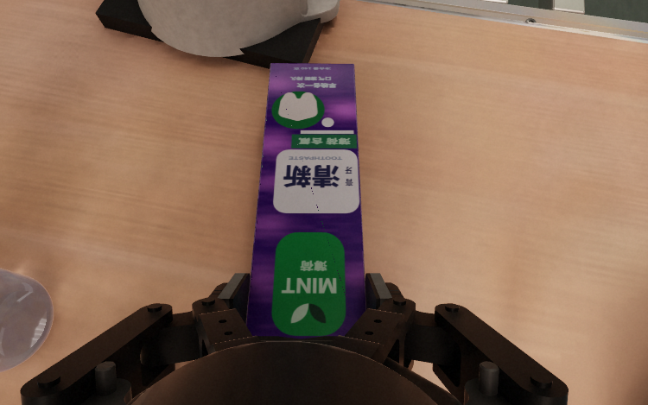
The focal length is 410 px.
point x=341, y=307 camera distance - 18.9 cm.
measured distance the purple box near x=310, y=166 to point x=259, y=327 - 9.1 cm.
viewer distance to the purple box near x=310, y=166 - 22.8 cm.
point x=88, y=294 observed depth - 25.6 cm.
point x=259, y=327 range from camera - 18.5 cm.
